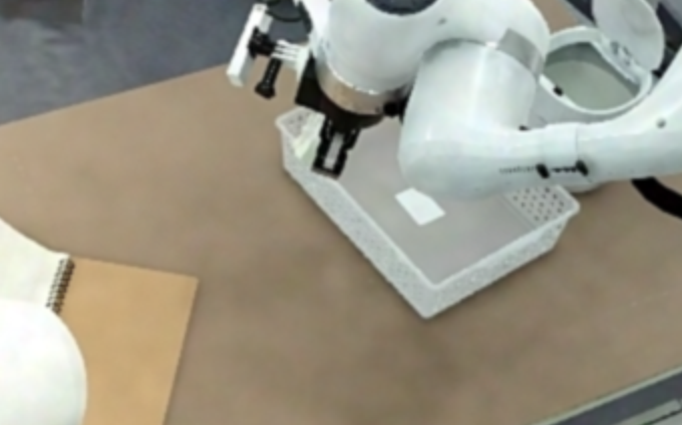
Is point (x=632, y=33) nearer to the camera than point (x=638, y=159), or the other way round? I'd say point (x=638, y=159).
what is distance between point (x=632, y=33) and point (x=598, y=419)
Roughly is fine. The distance is about 1.1 meters.
How far does point (x=57, y=29) lie from the point of view of this shot? Roughly is fine. 3.2 meters or so.
How far does point (x=638, y=381) lie from the point of view of this shot? Roughly is fine. 1.6 meters or so.
Which one is closer up, point (x=534, y=279) or point (x=598, y=419)? Point (x=534, y=279) is closer to the camera.
Please give distance of point (x=638, y=381) from point (x=452, y=83). Roughly is fine. Around 0.6 meters, point to point.
How far is point (x=452, y=83) from me, looking through this camera? Roughly is fine. Somewhere near 1.2 meters.
How far is point (x=57, y=29) away from point (x=534, y=279)? Roughly is fine. It comes to 1.7 meters.
